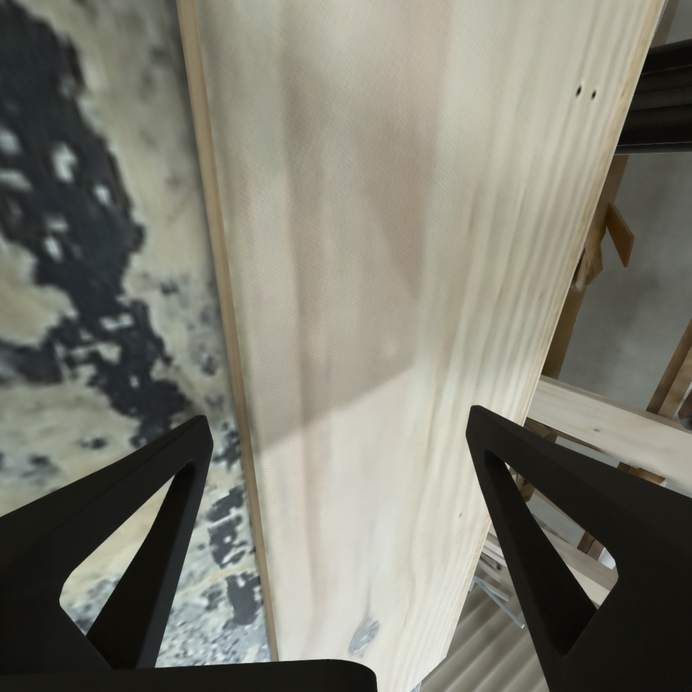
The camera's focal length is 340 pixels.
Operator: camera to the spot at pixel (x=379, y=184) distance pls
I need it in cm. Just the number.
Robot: 9.9
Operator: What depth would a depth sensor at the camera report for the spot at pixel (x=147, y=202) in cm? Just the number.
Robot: 8.6
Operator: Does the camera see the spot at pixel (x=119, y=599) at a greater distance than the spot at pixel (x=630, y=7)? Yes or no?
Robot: No
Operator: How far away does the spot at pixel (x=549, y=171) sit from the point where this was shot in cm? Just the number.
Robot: 14.0
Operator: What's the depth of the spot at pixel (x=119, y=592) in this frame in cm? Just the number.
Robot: 8.4
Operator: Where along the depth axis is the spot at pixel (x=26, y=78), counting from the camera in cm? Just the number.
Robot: 6.8
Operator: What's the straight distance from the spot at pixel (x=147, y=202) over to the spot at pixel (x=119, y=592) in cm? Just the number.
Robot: 9.9
